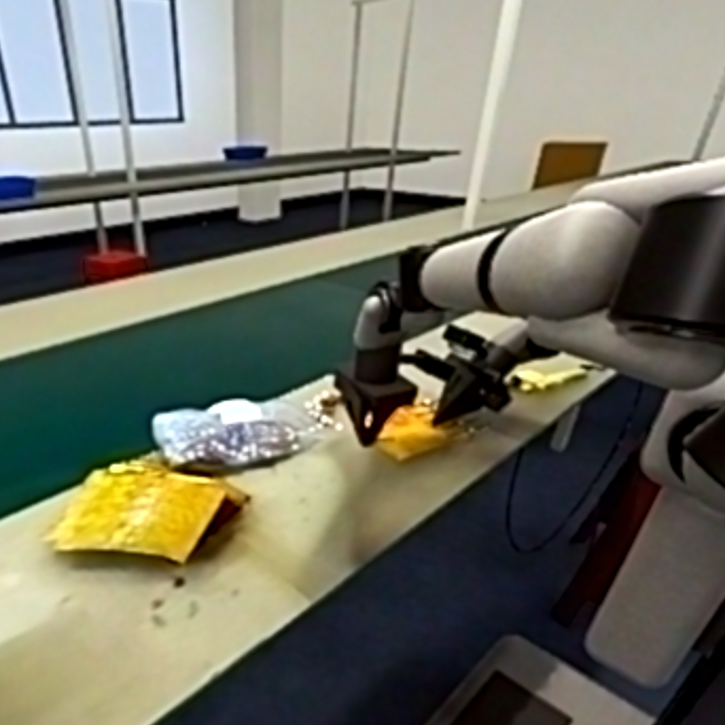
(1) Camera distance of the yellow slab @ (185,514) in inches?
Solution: 20.7 in.
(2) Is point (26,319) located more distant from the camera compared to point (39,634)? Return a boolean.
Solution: True
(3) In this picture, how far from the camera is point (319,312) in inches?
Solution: 53.8 in.
